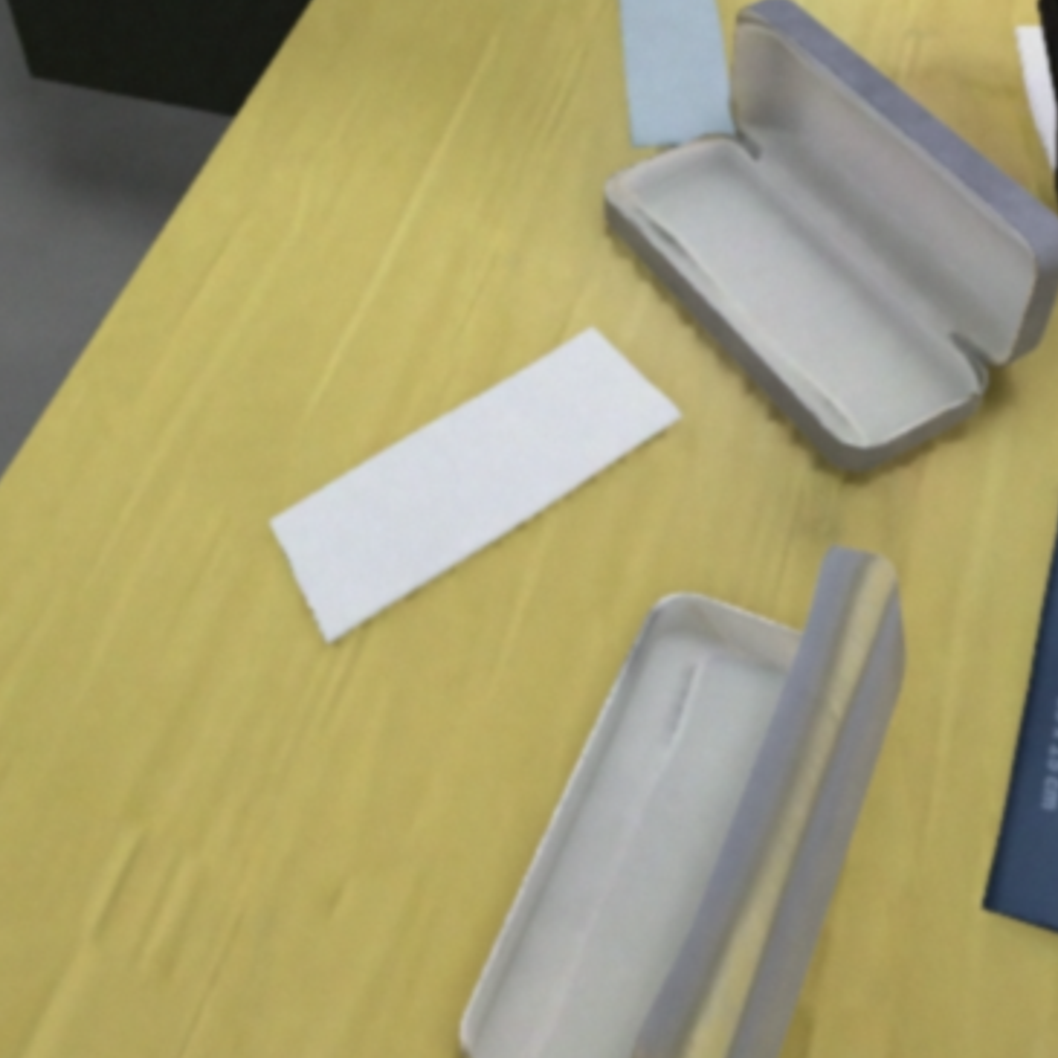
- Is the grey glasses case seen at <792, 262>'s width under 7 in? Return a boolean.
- true
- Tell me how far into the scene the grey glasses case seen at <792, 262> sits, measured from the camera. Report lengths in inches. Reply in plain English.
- 23 in from the camera.
